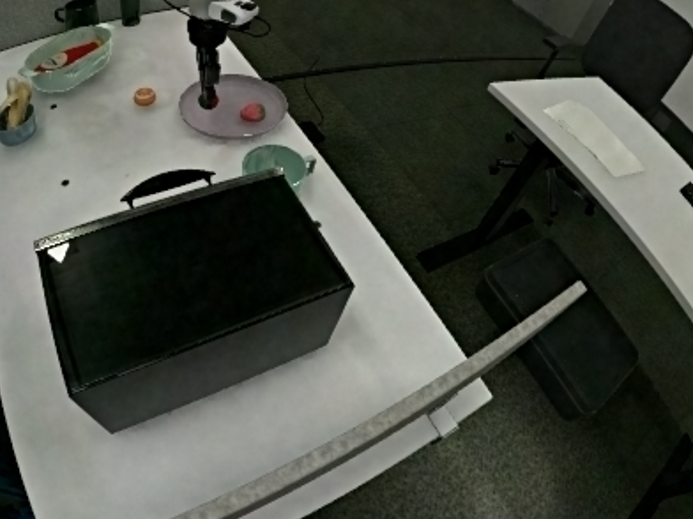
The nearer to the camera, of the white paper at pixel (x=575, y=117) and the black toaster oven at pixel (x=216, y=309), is the black toaster oven.
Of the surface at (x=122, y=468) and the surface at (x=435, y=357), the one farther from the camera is the surface at (x=435, y=357).
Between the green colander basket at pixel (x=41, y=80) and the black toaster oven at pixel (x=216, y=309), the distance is 0.874 m.
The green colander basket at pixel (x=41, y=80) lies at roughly 0.854 m from the camera.
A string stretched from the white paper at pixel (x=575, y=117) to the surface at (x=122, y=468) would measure 1.362 m.
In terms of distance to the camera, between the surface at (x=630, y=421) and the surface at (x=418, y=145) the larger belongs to the surface at (x=418, y=145).
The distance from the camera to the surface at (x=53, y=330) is 0.423 m.
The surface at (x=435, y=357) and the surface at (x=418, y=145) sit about 1.493 m from each other.
